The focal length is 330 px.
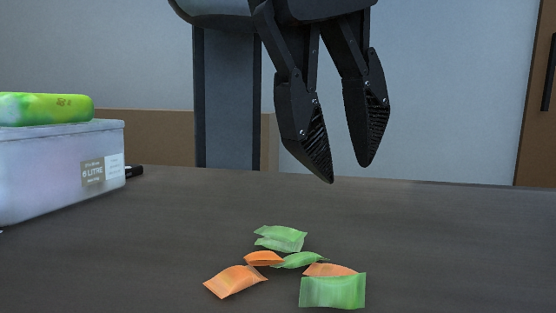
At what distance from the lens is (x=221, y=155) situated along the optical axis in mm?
729

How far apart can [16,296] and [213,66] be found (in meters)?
0.54

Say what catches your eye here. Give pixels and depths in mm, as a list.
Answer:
- green block (32, 113): 384 mm
- green candy (295, 236): 308 mm
- plastic storage box (92, 156): 453 mm
- orange candy (220, 286): 244 mm

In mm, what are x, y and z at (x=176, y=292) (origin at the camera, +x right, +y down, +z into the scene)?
(-76, 102, 245)

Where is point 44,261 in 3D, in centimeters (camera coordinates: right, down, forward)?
(-20.5, 9.2, 28.7)

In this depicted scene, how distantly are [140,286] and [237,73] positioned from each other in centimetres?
53.4

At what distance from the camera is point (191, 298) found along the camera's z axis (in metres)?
0.24

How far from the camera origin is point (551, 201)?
498mm

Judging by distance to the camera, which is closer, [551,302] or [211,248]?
[551,302]

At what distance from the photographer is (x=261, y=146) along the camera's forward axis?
215.3cm

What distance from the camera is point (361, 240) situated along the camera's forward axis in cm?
34.4

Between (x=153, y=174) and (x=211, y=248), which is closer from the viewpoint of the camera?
(x=211, y=248)

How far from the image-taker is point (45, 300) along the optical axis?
23.3 cm

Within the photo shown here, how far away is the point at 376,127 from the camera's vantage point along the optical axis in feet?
0.90

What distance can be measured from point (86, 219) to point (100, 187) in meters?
0.10

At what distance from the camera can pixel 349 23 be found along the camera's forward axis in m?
0.25

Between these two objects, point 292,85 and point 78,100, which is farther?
point 78,100

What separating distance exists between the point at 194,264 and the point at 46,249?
5.82 inches
